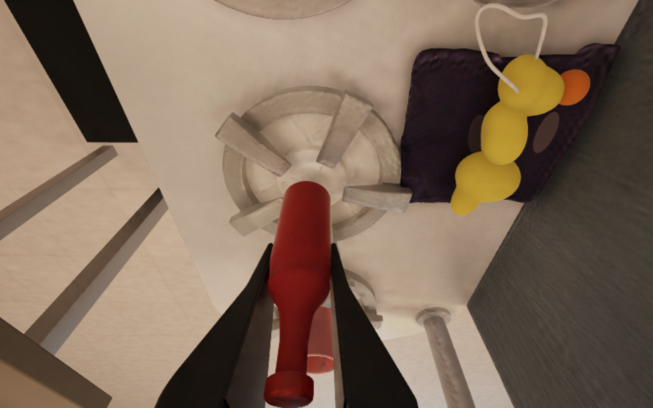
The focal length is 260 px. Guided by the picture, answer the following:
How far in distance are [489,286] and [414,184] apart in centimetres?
15.7

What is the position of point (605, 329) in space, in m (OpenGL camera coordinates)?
(0.165, -0.074, -0.156)

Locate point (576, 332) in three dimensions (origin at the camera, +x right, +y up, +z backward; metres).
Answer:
(0.165, -0.085, -0.174)

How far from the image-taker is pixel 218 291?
296mm

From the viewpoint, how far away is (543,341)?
0.659 ft

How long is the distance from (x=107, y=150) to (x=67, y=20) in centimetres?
29.2

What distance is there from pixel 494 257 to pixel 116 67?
0.34 m

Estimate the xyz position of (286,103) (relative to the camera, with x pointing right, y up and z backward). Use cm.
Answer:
(-2.4, 6.2, -16.1)

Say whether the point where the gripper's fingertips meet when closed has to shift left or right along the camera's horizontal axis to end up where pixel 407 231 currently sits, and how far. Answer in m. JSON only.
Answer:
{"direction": "right", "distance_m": 0.085}

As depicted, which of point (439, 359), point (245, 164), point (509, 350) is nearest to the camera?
point (245, 164)

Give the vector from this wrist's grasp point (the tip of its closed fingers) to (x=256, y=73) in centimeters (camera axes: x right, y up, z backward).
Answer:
(-3.1, 10.4, -1.9)

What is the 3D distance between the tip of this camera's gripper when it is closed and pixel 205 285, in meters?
0.20

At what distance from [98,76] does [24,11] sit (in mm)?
151

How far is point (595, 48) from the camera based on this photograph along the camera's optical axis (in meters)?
0.14

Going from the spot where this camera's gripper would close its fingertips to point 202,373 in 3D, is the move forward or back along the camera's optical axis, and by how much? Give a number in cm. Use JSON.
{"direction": "back", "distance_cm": 5.6}

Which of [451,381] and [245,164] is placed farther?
[451,381]

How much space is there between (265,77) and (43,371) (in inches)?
11.73

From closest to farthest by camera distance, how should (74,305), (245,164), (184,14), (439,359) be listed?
(184,14), (245,164), (439,359), (74,305)

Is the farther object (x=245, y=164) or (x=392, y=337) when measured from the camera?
(x=392, y=337)

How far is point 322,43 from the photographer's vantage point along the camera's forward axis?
150mm

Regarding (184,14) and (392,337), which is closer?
(184,14)

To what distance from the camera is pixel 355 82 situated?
163 mm

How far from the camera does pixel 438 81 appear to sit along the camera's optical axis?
0.15 metres

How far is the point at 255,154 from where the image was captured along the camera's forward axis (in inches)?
6.56

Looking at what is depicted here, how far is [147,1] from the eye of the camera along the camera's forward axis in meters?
0.14

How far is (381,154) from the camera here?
181 millimetres

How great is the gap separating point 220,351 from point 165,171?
6.29 inches
